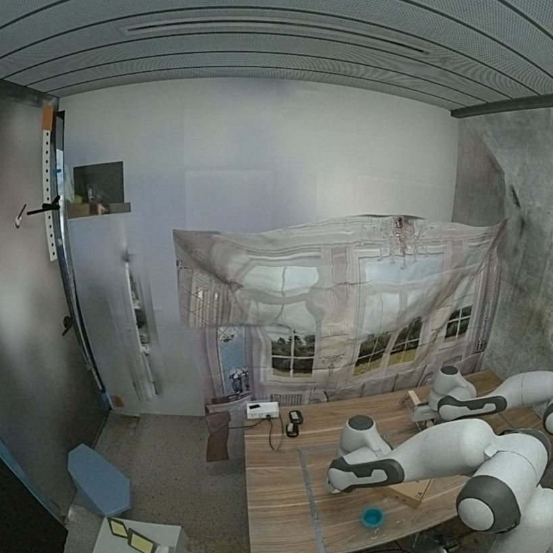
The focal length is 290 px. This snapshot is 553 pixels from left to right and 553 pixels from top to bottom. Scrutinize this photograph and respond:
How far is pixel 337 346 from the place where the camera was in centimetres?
111.2

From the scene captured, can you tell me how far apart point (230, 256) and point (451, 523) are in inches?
81.45

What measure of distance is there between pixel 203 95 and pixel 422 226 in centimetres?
133.2

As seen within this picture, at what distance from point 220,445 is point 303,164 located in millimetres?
1600

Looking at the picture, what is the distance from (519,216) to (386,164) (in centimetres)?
88.6

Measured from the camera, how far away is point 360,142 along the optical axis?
1.58 meters

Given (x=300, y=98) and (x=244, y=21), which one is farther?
(x=300, y=98)

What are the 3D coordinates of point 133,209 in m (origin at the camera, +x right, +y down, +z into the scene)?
(-0.855, -0.389, 1.566)

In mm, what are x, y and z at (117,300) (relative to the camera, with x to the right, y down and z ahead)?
(-1061, 165, 1747)

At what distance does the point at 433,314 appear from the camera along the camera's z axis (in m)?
1.21

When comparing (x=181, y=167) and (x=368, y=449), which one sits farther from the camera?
(x=181, y=167)

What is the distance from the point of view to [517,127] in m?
1.08

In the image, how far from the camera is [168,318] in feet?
6.02

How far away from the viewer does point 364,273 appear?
1031 millimetres

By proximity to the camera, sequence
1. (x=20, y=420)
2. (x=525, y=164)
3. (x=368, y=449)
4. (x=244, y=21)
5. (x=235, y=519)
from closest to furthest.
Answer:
1. (x=368, y=449)
2. (x=244, y=21)
3. (x=20, y=420)
4. (x=525, y=164)
5. (x=235, y=519)

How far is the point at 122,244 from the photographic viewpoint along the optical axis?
162.7 cm

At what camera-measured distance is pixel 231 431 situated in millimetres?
1275
